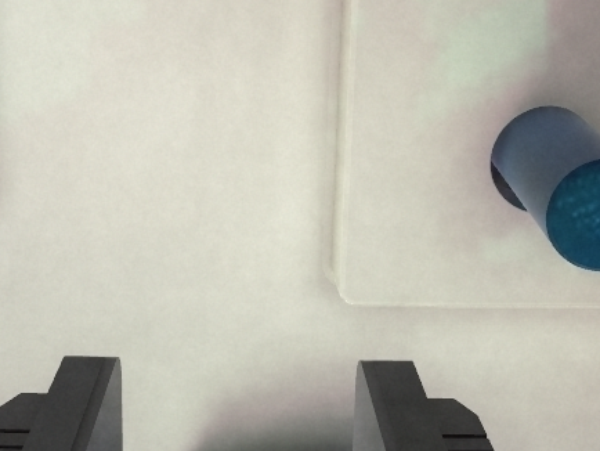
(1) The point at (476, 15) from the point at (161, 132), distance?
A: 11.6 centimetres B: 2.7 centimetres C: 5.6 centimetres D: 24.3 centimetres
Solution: C
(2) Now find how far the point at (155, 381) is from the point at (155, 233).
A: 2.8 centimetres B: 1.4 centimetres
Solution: A
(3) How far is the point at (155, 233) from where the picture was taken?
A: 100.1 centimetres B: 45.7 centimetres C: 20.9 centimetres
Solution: C
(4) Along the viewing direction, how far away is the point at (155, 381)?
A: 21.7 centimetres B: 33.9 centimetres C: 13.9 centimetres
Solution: A
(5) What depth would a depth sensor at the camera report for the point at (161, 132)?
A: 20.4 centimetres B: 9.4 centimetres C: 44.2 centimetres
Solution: A
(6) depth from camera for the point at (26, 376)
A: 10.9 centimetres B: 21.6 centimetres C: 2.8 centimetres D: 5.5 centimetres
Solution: B
